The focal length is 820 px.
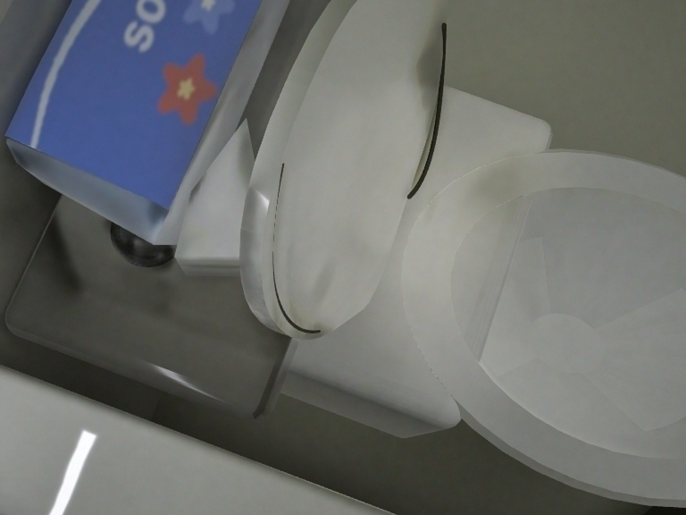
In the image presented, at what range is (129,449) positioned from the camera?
0.447m

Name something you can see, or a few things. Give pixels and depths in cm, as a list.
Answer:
- white oval slab (358, 126): 50.9 cm

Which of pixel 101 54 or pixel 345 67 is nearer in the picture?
pixel 345 67

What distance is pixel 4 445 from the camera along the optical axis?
44.5 centimetres

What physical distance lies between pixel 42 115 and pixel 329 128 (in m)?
0.187

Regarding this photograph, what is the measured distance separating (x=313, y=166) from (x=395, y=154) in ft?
0.714

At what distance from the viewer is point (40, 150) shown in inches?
19.70

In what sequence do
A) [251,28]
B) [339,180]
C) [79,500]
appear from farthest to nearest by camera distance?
[251,28]
[339,180]
[79,500]

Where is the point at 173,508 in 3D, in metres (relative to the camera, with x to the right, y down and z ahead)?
(-0.091, 0.134, 0.441)

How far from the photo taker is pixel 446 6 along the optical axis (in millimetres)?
666

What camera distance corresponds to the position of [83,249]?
0.581 metres

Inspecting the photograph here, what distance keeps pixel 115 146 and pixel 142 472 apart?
19.7 cm

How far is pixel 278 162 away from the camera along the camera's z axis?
0.386 metres

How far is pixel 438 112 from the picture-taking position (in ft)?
2.557

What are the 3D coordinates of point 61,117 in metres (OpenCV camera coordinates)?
(-0.173, -0.086, 0.506)

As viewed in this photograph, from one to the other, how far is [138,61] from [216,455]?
0.249m

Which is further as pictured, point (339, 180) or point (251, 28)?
point (251, 28)

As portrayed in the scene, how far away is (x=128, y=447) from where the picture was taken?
1.468ft
